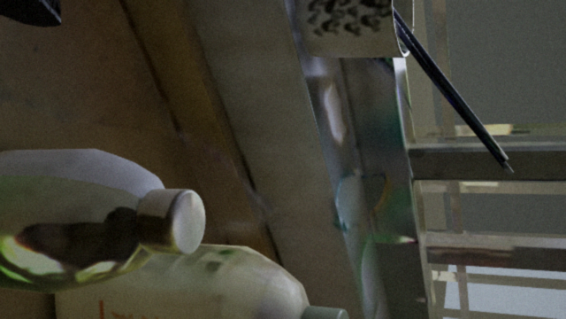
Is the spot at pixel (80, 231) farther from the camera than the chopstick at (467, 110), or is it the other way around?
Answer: the chopstick at (467, 110)
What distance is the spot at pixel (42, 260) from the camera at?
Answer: 292 mm
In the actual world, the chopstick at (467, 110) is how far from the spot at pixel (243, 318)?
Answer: 245 mm
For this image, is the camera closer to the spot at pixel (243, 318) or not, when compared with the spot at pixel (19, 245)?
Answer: no
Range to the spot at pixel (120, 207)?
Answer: 295 mm
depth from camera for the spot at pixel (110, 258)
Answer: 294 mm
